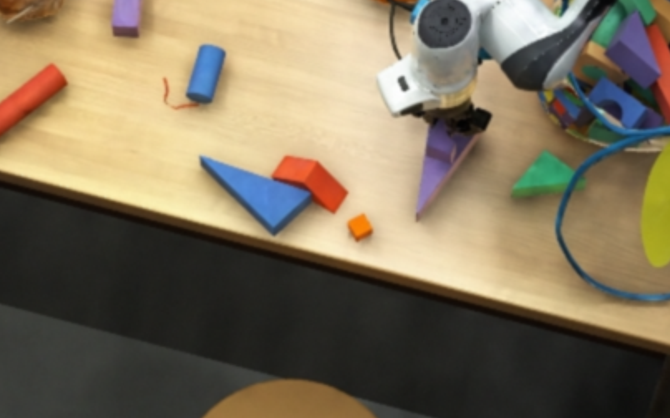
Find the depth of the small purple arch block near <440, 138>. (in feet)
Answer:
13.7 feet
Find the depth of the spot at pixel <246, 115>. (in feet)
Answer:
14.1 feet
Find the depth of the spot at pixel <5, 259>. (in feet)
Answer:
17.4 feet
Find the depth of the spot at pixel <566, 43>. (in feet)
Answer:
12.8 feet
Find the depth of the spot at pixel <120, 352>. (in feet)
Answer:
17.2 feet
Find the depth of the spot at pixel <632, 360>. (in feet)
Answer:
17.1 feet
How much more distant from the viewpoint is the spot at pixel <569, 364> than the spot at pixel <667, 55>? (in feet)
Answer:
3.6 feet
